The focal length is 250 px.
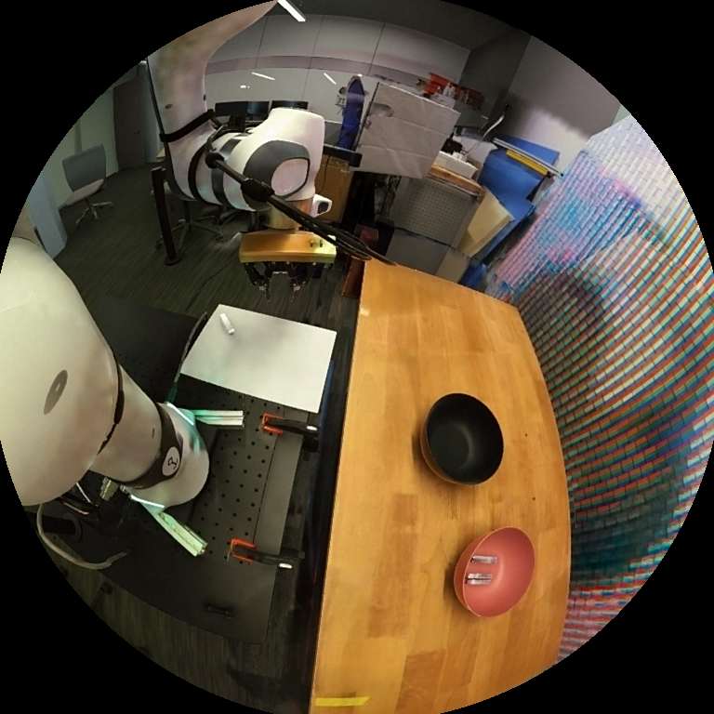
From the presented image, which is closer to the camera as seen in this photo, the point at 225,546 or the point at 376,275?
the point at 225,546

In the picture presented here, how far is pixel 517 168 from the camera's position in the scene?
43.06 inches

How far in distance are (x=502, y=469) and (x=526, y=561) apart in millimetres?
209

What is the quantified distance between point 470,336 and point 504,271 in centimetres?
87.6

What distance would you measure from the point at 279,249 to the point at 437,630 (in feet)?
2.15

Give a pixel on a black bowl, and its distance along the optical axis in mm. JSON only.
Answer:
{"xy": [469, 425], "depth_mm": 464}

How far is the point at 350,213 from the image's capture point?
1492 millimetres

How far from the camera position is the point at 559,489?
0.43 m

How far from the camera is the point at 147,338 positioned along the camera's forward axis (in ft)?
1.46

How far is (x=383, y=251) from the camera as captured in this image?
1.68 metres

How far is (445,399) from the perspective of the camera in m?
0.44

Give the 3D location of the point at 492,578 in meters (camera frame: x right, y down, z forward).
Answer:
(0.252, 0.414, 0.292)

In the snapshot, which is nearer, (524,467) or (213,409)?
(213,409)

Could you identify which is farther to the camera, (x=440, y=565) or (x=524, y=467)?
(x=524, y=467)

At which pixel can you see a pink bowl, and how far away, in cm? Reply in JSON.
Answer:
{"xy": [505, 590], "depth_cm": 26.0}

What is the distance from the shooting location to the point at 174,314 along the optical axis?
501mm

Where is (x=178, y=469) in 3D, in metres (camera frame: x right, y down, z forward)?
(-0.221, 0.138, 0.235)

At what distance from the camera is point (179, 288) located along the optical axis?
1.42 meters

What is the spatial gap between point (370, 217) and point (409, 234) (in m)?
0.37
